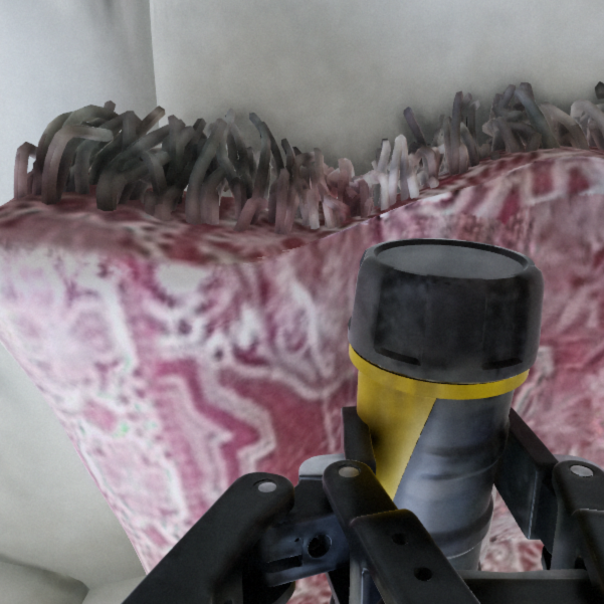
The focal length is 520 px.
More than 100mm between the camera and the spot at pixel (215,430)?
Yes.
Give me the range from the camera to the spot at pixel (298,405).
Roughly 251mm from the viewpoint.
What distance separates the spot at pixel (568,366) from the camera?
Looks like 284mm.
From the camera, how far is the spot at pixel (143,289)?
197mm, roughly.
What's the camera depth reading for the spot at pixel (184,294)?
198mm, roughly.
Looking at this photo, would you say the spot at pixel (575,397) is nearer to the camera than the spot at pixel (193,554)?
No.
